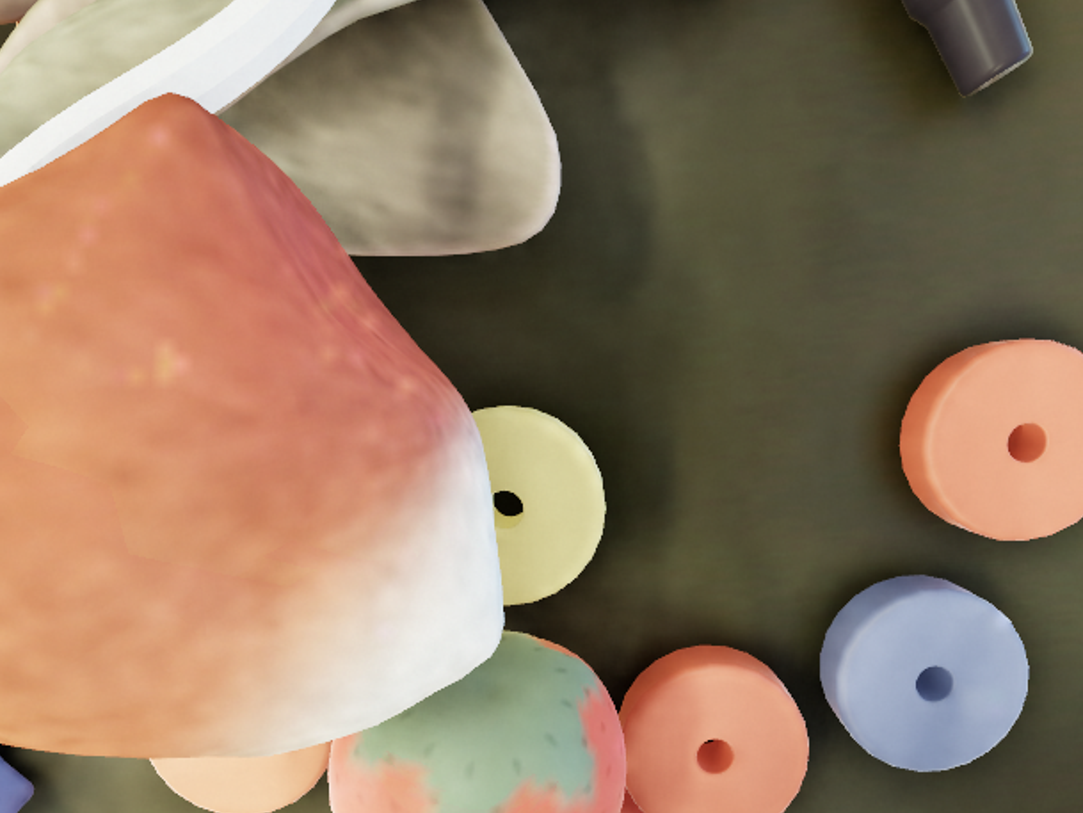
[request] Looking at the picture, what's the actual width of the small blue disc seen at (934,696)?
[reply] Around 1.5 in.
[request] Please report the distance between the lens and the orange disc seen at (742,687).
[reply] Around 4.8 in.
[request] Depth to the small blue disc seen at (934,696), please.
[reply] Around 4.9 in.
